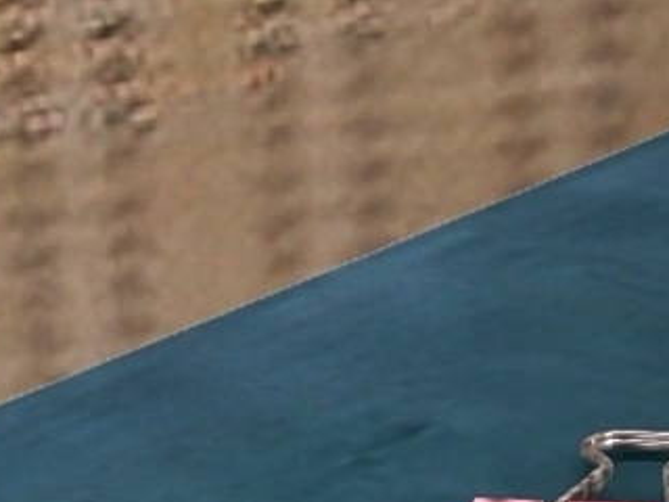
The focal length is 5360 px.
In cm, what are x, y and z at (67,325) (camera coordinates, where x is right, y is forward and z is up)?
(-6.5, 130.0, -1.8)

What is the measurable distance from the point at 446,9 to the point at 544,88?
35mm

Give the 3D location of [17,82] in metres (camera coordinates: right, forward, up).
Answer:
(-0.075, 1.274, 0.040)

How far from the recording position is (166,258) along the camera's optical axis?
1.303 meters

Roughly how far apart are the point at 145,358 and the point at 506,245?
0.057m

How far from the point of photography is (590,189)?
0.715 meters

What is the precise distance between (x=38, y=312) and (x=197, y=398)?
643mm

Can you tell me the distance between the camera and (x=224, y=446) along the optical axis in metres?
0.643

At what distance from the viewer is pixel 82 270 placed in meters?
1.297

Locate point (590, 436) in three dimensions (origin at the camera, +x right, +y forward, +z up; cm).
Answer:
(3.1, 64.2, -2.2)

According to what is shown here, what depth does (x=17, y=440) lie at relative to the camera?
64.7cm

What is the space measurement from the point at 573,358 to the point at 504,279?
2.7cm

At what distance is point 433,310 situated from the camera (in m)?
0.679

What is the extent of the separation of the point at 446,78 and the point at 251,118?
0.050 m

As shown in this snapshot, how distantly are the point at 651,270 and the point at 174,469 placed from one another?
0.082m

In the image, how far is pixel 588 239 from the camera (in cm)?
69.9

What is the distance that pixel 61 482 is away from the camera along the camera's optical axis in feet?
2.084

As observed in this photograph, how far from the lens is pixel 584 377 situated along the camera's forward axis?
658 millimetres
